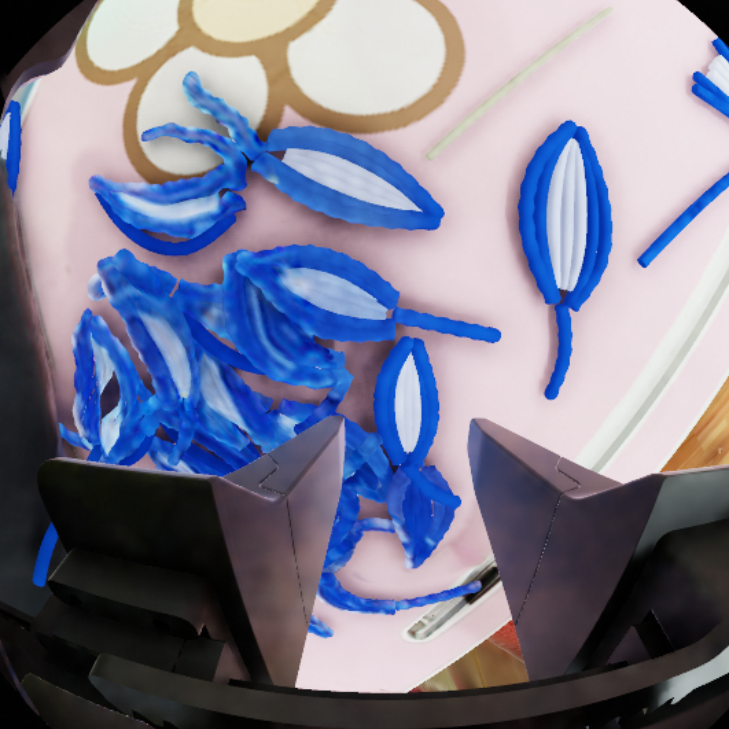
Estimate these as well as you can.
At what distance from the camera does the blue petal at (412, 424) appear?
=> 149 mm
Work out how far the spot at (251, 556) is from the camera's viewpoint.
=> 48 mm
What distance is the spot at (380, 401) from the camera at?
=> 143 mm
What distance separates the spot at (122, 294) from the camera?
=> 115 mm
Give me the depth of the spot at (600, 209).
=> 126 mm
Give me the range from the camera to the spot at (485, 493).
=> 92 mm
